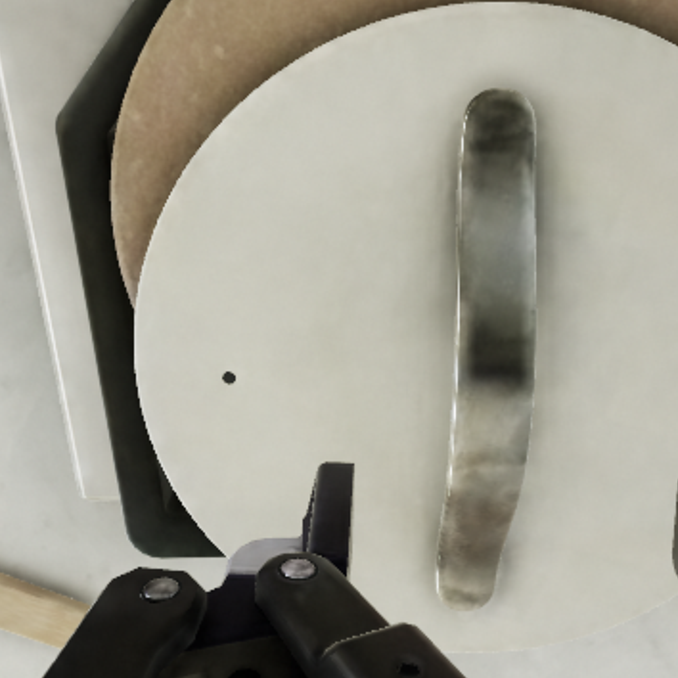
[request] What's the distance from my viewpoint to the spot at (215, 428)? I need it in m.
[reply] The depth is 0.246 metres.
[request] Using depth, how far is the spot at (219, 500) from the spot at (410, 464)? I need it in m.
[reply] Somewhere around 0.061 metres.
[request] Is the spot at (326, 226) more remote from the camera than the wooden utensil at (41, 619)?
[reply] no
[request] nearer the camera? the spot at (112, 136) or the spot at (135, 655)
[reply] The closer one is the spot at (135, 655).
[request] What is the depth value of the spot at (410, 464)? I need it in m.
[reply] Around 0.246 metres.
